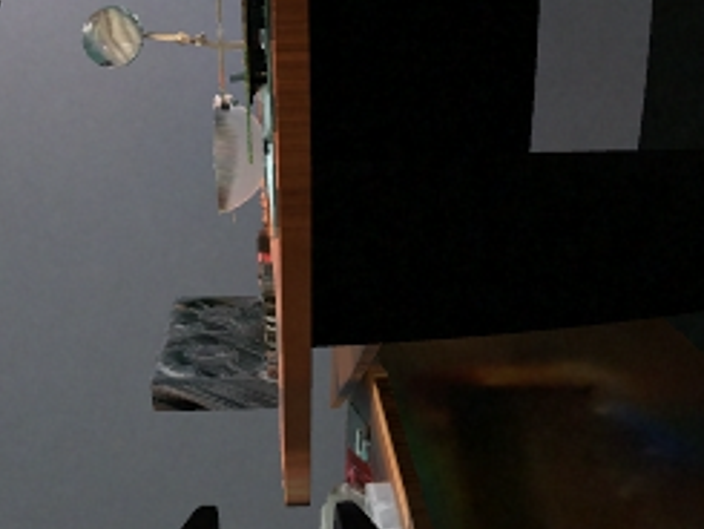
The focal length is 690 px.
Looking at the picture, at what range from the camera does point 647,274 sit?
675 mm

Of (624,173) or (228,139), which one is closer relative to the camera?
(228,139)

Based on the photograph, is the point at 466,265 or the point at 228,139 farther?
the point at 466,265

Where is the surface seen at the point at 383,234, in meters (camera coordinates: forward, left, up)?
(0.758, -0.035, 0.033)

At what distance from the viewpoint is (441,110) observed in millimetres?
966

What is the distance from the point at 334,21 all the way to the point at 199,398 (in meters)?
0.59

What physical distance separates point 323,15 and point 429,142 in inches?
9.42

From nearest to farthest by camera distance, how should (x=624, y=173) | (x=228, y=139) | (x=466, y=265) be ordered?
(x=228, y=139), (x=466, y=265), (x=624, y=173)

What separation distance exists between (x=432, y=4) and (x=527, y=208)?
31.0 centimetres

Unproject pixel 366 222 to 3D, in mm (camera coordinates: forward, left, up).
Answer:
(786, -16, 47)

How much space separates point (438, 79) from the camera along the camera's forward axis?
37.19 inches

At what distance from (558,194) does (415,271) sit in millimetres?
304

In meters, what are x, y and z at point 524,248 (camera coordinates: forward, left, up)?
(0.729, -0.186, 0.015)

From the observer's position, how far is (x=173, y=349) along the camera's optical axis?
0.54m

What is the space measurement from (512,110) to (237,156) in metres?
0.52

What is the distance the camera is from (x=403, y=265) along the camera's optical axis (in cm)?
69.0

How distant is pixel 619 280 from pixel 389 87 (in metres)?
0.44

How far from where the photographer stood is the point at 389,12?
0.89 meters

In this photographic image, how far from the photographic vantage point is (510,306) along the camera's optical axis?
621 millimetres

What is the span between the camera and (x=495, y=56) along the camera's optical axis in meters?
0.94

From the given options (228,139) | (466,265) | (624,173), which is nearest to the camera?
(228,139)

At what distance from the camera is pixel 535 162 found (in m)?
0.99
